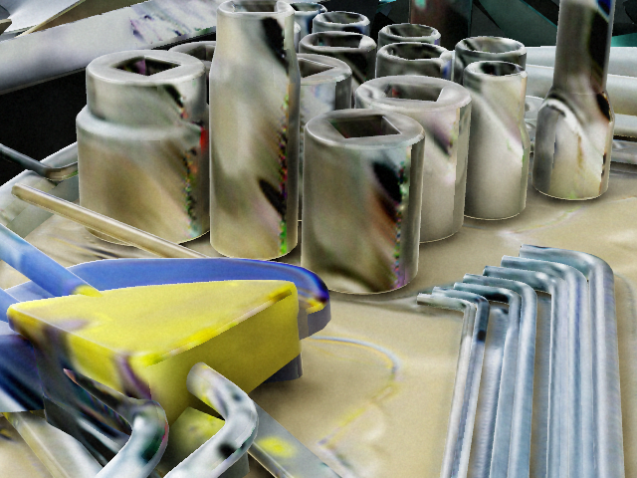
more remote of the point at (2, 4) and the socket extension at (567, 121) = the point at (2, 4)
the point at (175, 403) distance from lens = 25.5 cm
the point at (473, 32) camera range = 134.2 cm
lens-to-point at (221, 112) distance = 33.8 cm
